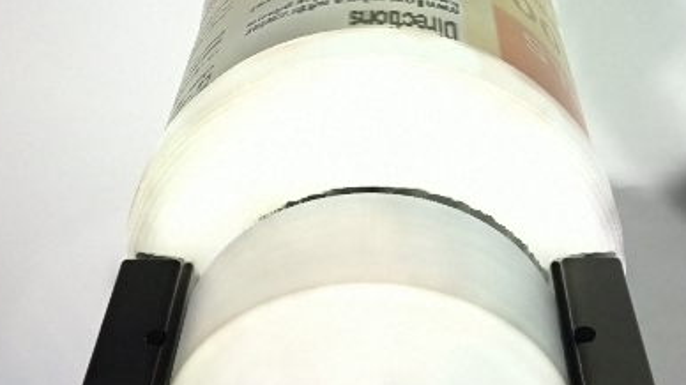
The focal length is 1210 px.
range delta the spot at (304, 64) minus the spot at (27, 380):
-16 cm.
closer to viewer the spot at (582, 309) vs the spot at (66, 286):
The spot at (582, 309).
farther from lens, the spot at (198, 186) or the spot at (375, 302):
The spot at (198, 186).
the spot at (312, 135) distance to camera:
12 cm.
